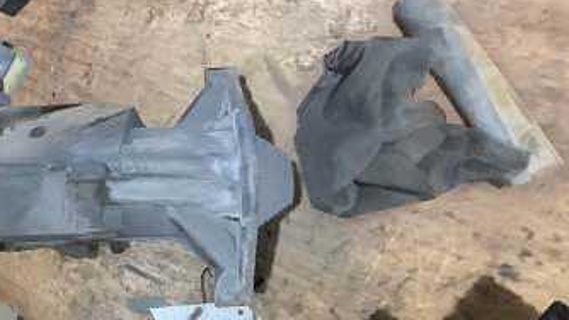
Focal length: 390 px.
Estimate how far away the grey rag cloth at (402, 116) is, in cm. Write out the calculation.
Actual size ≈ 12.1 cm
Edge pixels: (387, 35), (419, 202)
Size in pixels = √((419 - 387)² + (202 - 35)²) = 170 px
Depth = focal length · actual size / size in pixels = 390 · 12.1 / 170 = 27.8 cm
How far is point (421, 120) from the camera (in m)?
0.271
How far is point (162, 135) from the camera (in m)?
0.259
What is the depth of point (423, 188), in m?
0.269
